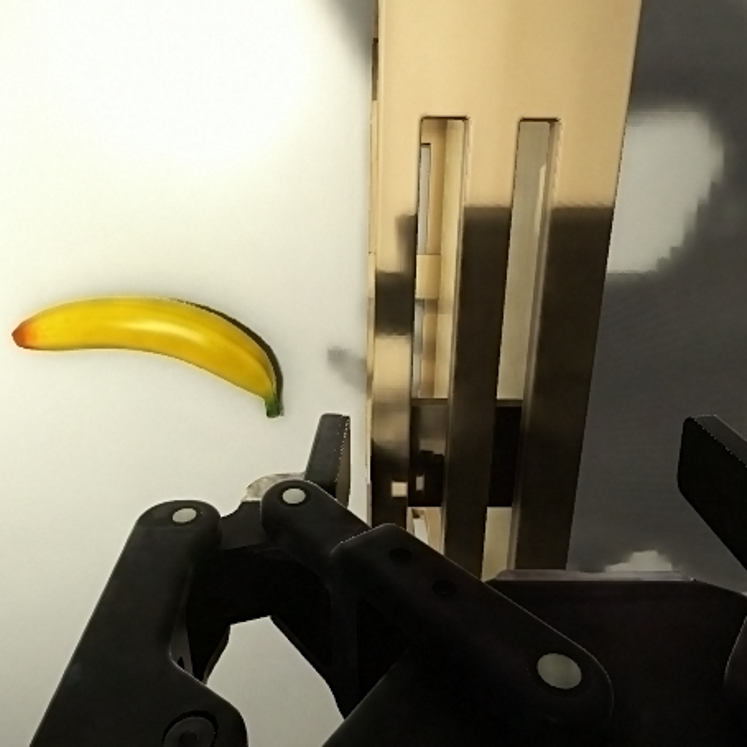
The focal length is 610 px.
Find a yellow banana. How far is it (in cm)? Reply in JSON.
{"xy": [73, 320], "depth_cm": 39.2}
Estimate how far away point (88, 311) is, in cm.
39.3
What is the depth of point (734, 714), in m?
0.069
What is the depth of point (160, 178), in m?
0.398
